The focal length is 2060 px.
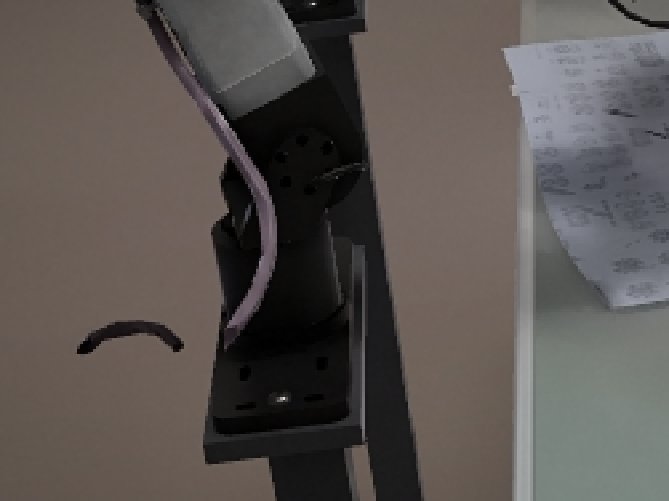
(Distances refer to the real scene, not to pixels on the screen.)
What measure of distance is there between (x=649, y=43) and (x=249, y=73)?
1.737 feet

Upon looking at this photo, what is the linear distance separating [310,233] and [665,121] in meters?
0.38

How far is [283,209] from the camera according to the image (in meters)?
1.04

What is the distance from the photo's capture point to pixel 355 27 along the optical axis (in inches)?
62.54

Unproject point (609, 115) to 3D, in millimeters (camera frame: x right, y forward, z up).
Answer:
(182, 1359, 89)

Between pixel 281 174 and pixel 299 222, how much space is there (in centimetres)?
2.8

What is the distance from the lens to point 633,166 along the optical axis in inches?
50.57

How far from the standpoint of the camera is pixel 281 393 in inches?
40.80

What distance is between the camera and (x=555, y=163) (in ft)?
4.28

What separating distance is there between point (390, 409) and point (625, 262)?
0.69 metres

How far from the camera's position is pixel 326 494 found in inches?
44.83

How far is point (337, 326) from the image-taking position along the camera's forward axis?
1095 millimetres

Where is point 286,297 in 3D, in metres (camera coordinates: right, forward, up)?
(-0.025, 1.076, -0.024)

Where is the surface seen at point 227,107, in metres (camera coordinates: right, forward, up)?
(-0.053, 1.030, 0.071)

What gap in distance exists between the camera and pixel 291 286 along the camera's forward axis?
1.07 m

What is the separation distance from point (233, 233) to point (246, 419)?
0.11m

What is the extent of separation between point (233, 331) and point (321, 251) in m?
0.11

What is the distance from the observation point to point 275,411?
40.43 inches
